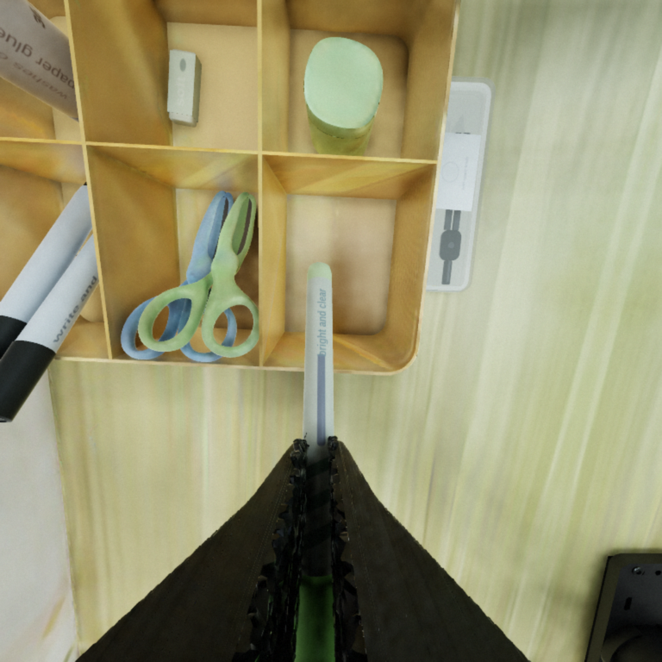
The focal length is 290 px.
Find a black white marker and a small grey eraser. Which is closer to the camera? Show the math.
Black white marker: pixel (76, 289), depth ≈ 16.8 cm
Small grey eraser: pixel (185, 68), depth ≈ 19.1 cm
Comparison: 16.8 < 19.1
Answer: black white marker
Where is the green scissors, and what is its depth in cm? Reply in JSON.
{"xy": [229, 236], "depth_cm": 18.5}
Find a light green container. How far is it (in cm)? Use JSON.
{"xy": [324, 140], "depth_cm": 18.0}
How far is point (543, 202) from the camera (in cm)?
21.8
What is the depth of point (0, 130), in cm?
17.4
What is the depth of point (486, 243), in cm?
22.4
